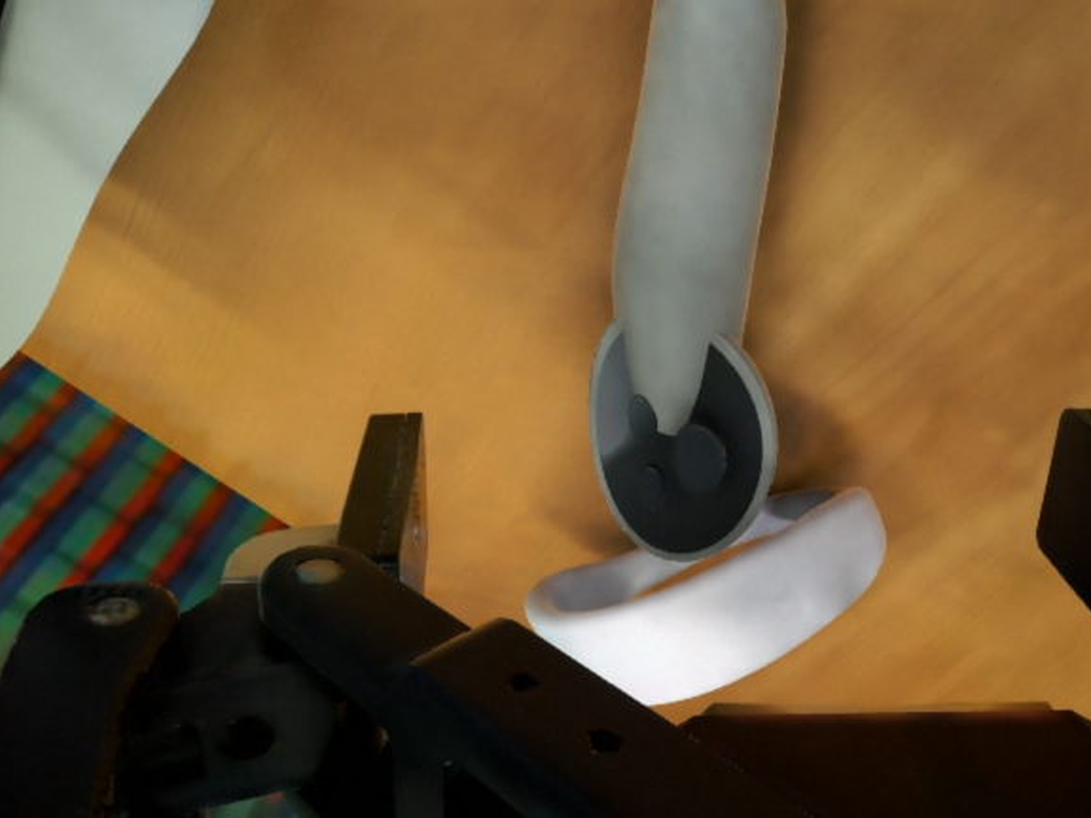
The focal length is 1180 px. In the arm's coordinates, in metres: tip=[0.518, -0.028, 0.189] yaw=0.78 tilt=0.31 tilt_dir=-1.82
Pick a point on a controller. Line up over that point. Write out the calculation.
Controller: pixel (737, 616)
Where the gripper would land: (780, 107)
Offset right in the image ≈ 0.007 m (measured parallel to the ground, though from here the point appears left of the landing spot)
Offset up in the image ≈ -0.091 m
Image right, in the arm's axes = (cos(yaw), sin(yaw)) = (cos(0.78), sin(0.78)) = (0.711, 0.703)
Image up, in the arm's axes = (-sin(yaw), cos(yaw)) = (-0.703, 0.711)
Move = offset right · image right + offset up · image up = 0.007 · (0.711, 0.703) + (-0.091) · (-0.703, 0.711) = (0.069, -0.060) m
Goal = tip + move = (0.518, -0.028) + (0.069, -0.060) = (0.587, -0.088) m
Distance to move = √(0.069² + (-0.060)²) = 0.091 m
Lined up before the move (within 0.02 m)? 0.091 ≥ 0.02, so no
